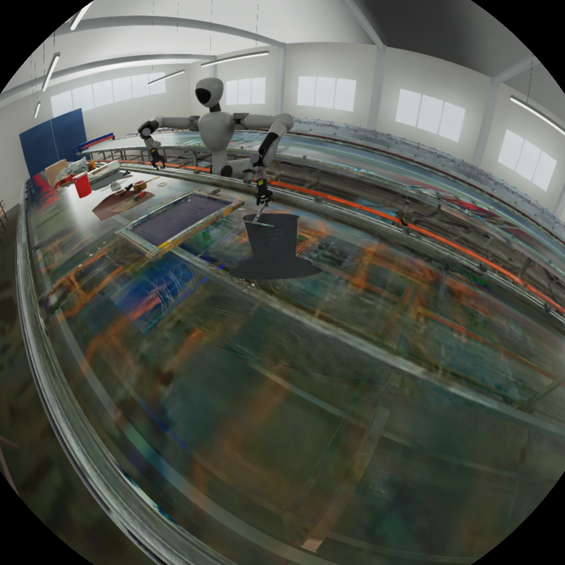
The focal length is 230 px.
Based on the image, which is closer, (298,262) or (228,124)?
(298,262)

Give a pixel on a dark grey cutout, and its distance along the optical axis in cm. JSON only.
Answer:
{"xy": [280, 252], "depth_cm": 88.2}

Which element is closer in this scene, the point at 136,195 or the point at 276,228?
the point at 276,228

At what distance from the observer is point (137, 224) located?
3.337ft

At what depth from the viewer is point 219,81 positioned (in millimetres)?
1065

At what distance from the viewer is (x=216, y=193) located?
1228 mm

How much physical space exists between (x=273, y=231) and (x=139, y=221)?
27.67 inches

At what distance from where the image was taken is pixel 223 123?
1.247m

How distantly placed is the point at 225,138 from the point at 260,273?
113.6 centimetres

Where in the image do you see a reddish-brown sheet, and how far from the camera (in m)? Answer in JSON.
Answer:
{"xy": [101, 212], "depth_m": 1.181}

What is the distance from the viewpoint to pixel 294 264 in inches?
32.93

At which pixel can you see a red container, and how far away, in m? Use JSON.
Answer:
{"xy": [81, 190], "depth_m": 1.397}

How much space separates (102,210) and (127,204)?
23.3cm

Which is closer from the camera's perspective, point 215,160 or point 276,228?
point 276,228

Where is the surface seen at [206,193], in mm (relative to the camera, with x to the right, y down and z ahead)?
(-440, -510, 1233)

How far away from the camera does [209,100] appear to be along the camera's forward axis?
1.131 meters

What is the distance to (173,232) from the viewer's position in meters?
0.968

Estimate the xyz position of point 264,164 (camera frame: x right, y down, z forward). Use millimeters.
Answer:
(-91, -602, 1084)

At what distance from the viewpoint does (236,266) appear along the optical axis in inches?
32.05

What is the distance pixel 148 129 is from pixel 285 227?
1.099 m
